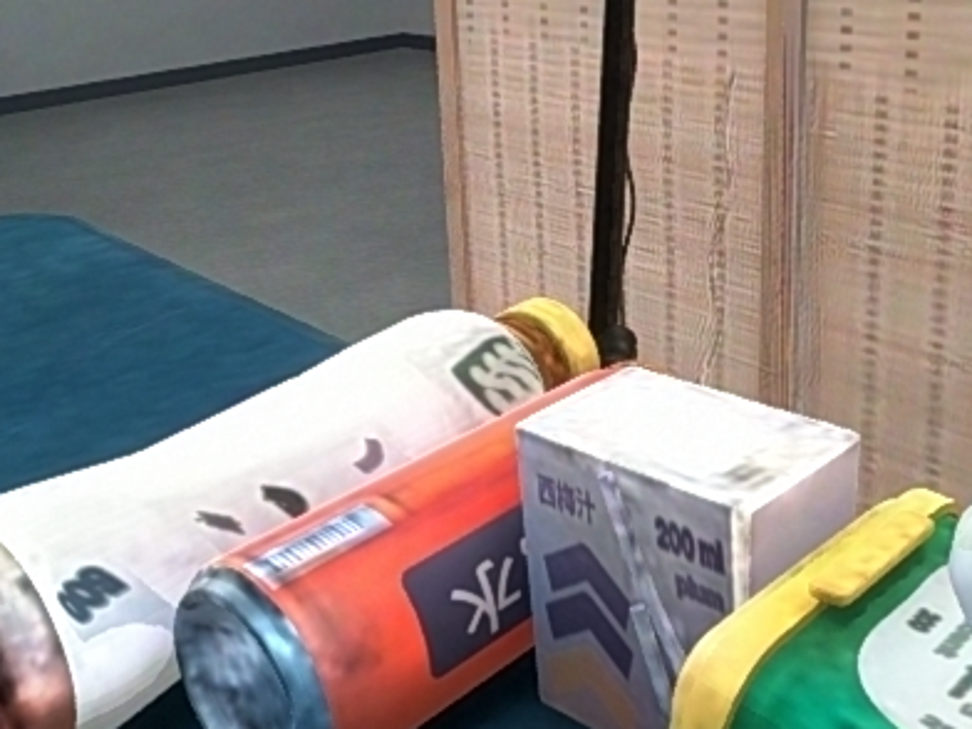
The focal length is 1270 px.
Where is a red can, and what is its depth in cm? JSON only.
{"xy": [271, 621], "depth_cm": 26.3}
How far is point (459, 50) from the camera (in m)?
1.410
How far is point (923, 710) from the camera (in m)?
0.207
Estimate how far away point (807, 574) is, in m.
0.234
